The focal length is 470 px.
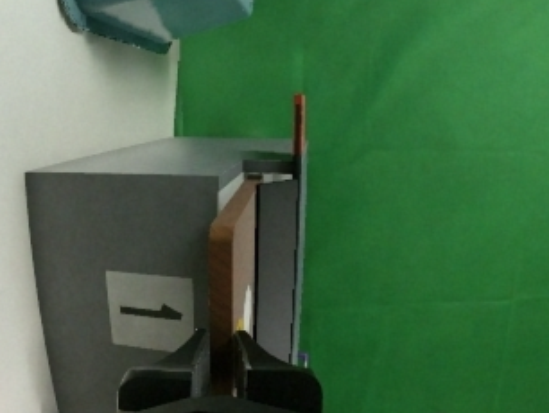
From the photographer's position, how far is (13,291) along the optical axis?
21.9cm

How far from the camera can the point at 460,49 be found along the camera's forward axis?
0.480 meters

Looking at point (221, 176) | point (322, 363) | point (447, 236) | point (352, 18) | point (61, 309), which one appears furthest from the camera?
point (322, 363)

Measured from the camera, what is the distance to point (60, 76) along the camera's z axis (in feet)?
0.841

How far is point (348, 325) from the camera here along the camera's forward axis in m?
0.556

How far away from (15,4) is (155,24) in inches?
6.09

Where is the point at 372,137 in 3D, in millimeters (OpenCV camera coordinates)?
(110, -77, 511)

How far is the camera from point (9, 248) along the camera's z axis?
216 millimetres

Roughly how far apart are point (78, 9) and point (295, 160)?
6.65 inches

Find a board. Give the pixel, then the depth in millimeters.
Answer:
[221,266], 182 millimeters

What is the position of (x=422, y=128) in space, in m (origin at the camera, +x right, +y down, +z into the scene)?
(0.168, -0.087, 0.504)

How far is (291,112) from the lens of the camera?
51.4 cm

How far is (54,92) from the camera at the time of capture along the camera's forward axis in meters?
0.252

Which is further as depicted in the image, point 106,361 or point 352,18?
point 352,18

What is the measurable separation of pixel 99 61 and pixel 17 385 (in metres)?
0.224

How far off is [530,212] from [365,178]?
0.212 metres

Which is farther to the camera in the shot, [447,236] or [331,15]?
[447,236]

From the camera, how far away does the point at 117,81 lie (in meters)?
0.341
